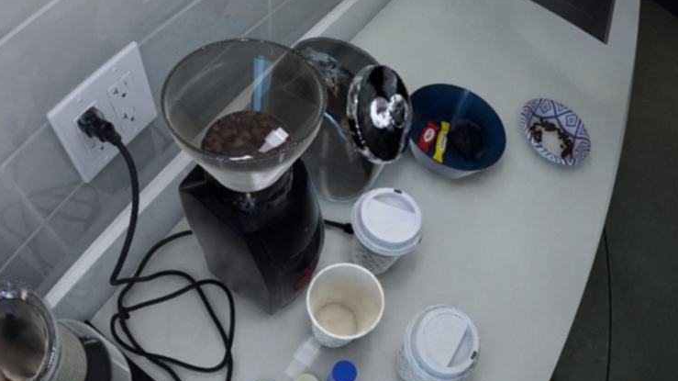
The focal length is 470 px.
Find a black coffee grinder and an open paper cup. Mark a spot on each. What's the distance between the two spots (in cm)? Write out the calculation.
Black coffee grinder: at (230, 226), depth ~ 45.1 cm
Open paper cup: at (360, 303), depth ~ 58.6 cm
Offset across the image ~ 18.1 cm
Depth offset = 58.6 - 45.1 = 13.5 cm
Total distance = sqrt(offset across the image**2 + depth offset**2) = sqrt(18.1**2 + 13.5**2) = 22.6 cm
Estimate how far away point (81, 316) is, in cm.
58.5
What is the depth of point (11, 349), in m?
0.411
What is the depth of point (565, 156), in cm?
75.1
